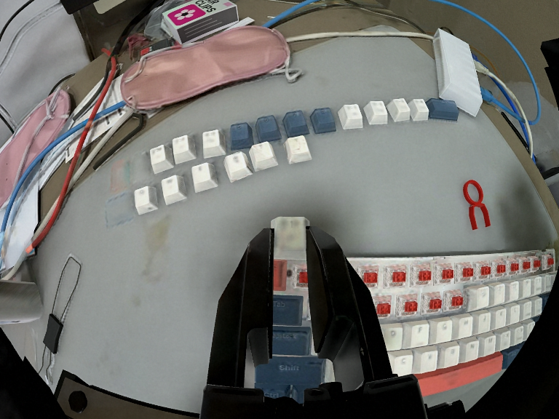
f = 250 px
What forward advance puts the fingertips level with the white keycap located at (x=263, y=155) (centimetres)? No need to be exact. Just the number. 8
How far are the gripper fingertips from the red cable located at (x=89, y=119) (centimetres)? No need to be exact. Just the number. 23
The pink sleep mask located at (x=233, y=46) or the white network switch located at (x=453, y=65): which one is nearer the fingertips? pink sleep mask
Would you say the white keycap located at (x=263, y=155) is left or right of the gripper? left
